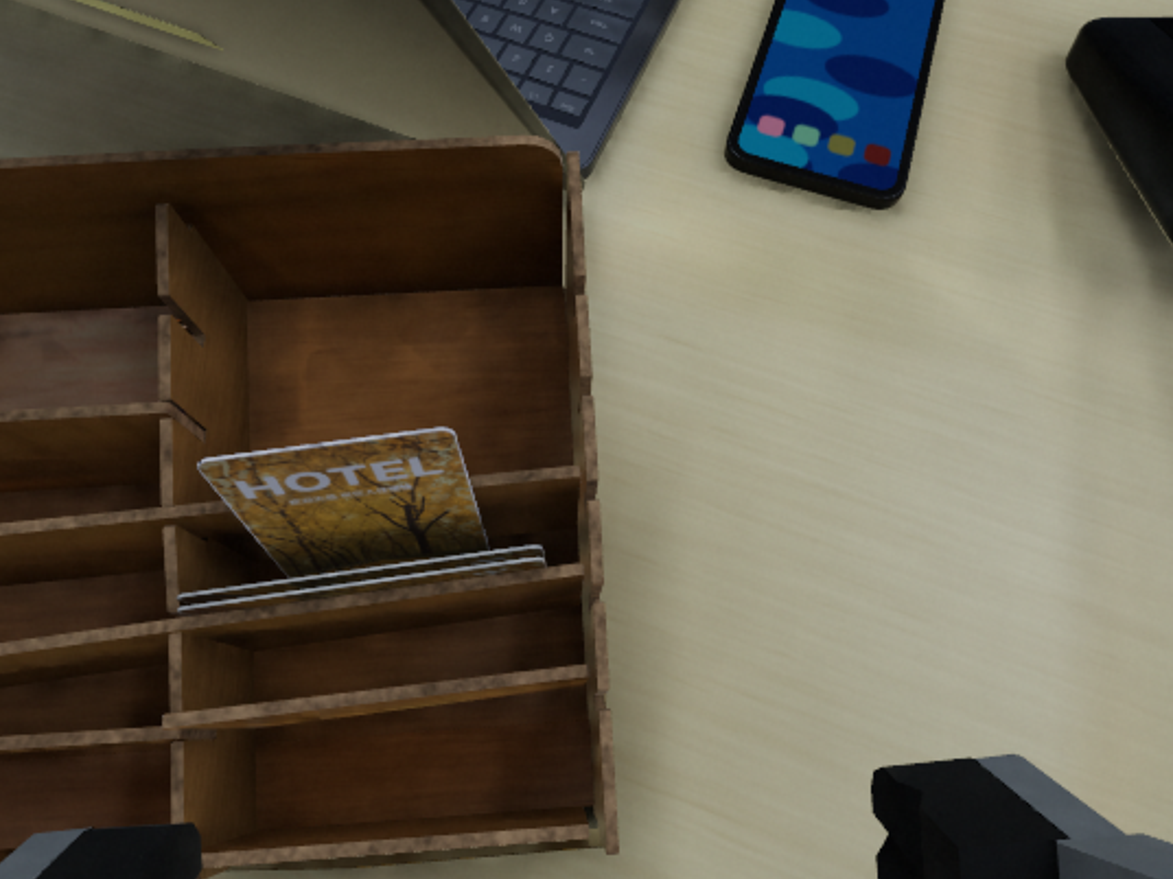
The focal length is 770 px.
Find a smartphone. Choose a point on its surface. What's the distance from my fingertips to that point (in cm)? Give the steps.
Where the fingertips would meet: at (545, 854), depth ≈ 8.1 cm
Smartphone: at (867, 77), depth ≈ 36.5 cm
Ahead = object depth - fingertip depth = 36.5 - 8.1 = 28.4 cm
Right of the fingertips ≈ 14.5 cm
Down from the fingertips ≈ -18.3 cm
Total distance = √(ahead² + right² + down²) = √(28.4² + 14.5² + (-18.3)²) = 36.8 cm
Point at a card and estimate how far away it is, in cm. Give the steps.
Location: (208, 608)
Opposite edges: (179, 612), (544, 561)
Apparent size = √((544 - 179)² + (612 - 561)²) = 369 px
Real size ≈ 8.5 cm
Distance from the camera = focal length · real size / apparent size = 770 · 8.5 / 369 = 17.7 cm
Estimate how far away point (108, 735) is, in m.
0.179
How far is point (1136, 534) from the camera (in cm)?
27.9
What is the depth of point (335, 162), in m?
0.182
